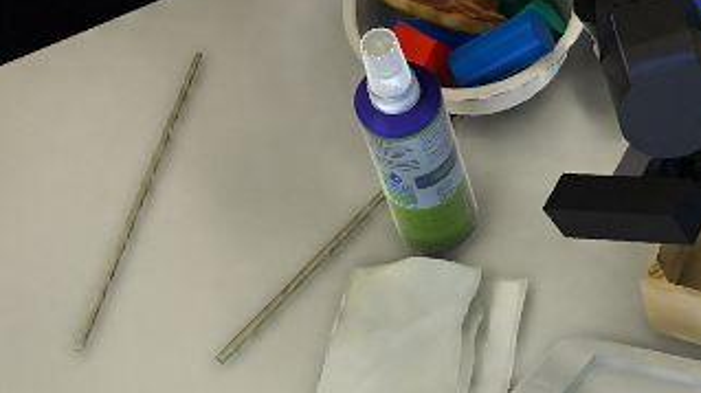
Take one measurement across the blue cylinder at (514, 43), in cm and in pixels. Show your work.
Real span ≈ 6.3 cm
Edge pixels: (455, 77), (547, 26)
Span in the image = √((547 - 455)² + (77 - 26)²) = 105 px
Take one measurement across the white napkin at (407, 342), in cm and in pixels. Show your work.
Real span ≈ 11.4 cm
Edge pixels: (331, 327), (513, 364)
Span in the image = √((513 - 331)² + (364 - 327)²) = 186 px
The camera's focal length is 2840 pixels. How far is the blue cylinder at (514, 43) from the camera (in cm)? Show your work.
Distance = focal length · real span / span in the image = 2840 · 6.3 / 105 = 170.4 cm
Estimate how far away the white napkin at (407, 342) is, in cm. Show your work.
Distance = focal length · real span / span in the image = 2840 · 11.4 / 186 = 174.1 cm
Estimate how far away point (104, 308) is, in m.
1.726
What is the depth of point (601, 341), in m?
1.666
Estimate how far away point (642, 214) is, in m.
1.492
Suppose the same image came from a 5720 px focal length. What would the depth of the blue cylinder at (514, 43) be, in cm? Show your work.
Distance = focal length · real span / span in the image = 5720 · 6.3 / 105 = 343.2 cm
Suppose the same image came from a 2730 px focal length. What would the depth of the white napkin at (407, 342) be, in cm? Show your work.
Distance = focal length · real span / span in the image = 2730 · 11.4 / 186 = 167.3 cm
